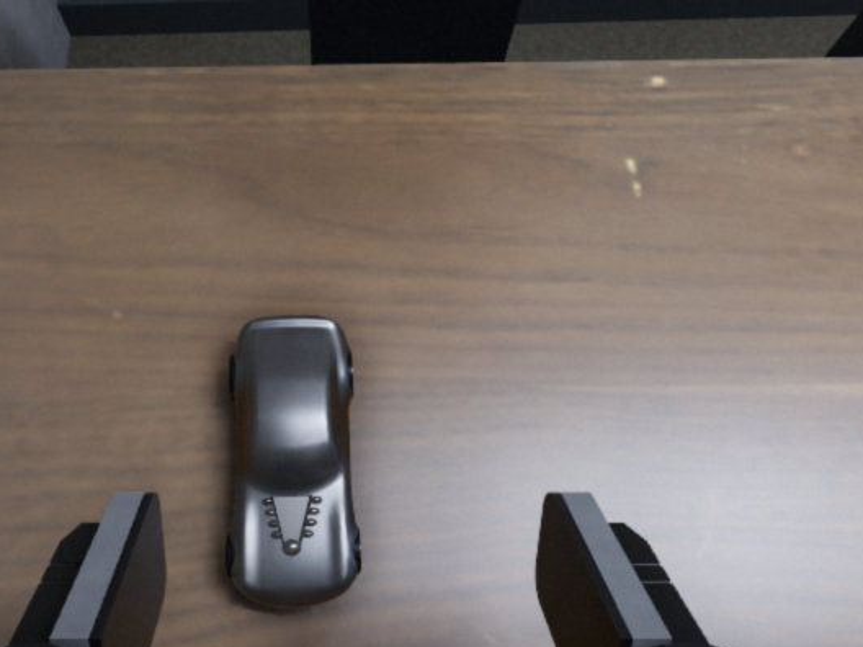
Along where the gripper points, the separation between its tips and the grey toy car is 51 millimeters.
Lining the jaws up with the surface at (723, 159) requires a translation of 115 millimeters to the right and 42 millimeters up.
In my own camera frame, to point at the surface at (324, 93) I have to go up.
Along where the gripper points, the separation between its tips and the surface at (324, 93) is 150 millimeters.
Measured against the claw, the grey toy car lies left.
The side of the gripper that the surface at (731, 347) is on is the right.
